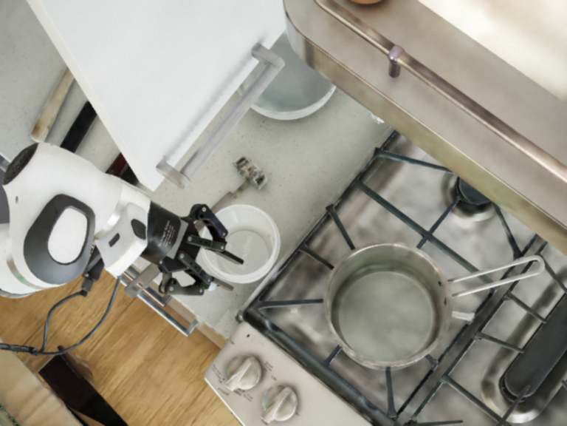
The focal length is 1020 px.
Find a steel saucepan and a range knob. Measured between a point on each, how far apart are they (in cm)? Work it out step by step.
Steel saucepan: at (362, 303), depth ≈ 148.4 cm
Range knob: at (284, 400), depth ≈ 146.2 cm
Gap across the image ≈ 17.7 cm
Depth gap = 148.4 − 146.2 = 2.2 cm
Distance = √(gap across the image² + depth gap²) = √(17.7² + 2.2²) = 17.8 cm
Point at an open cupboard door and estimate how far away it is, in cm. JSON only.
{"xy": [145, 103], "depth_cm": 91.6}
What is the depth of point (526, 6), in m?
0.726
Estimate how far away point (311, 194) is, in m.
1.583
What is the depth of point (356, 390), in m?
1.487
